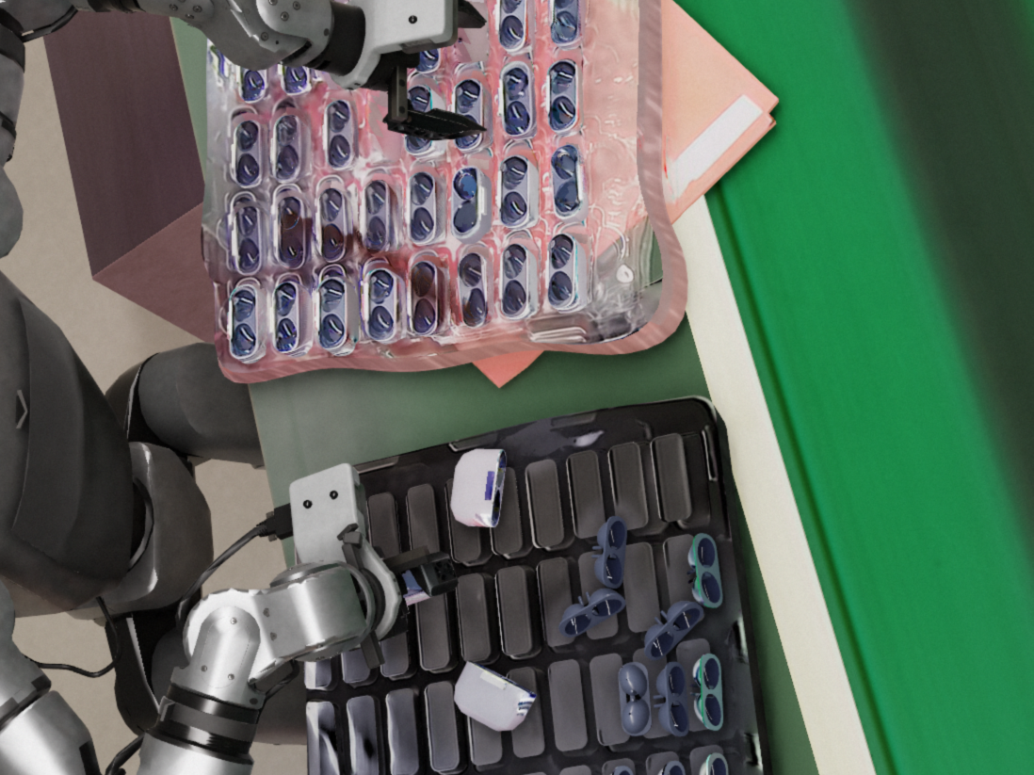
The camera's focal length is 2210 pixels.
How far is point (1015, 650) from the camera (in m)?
1.479
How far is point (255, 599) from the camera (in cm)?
136.9
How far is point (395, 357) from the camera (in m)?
1.654
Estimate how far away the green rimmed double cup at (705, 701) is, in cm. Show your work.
Physical size ≈ 4.9 cm
Opposite edges: (704, 654), (707, 728)
Size in pixels = √((707 − 704)² + (728 − 654)²) = 74 px
Distance = focal length × physical size / size in pixels = 2210 × 4.9 / 74 = 146.3 cm
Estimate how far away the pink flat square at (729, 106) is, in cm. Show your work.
Physical size ≈ 8.6 cm
Opposite edges: (662, 107), (774, 106)
Size in pixels = √((774 − 662)² + (107 − 106)²) = 112 px
Distance = focal length × physical size / size in pixels = 2210 × 8.6 / 112 = 169.7 cm
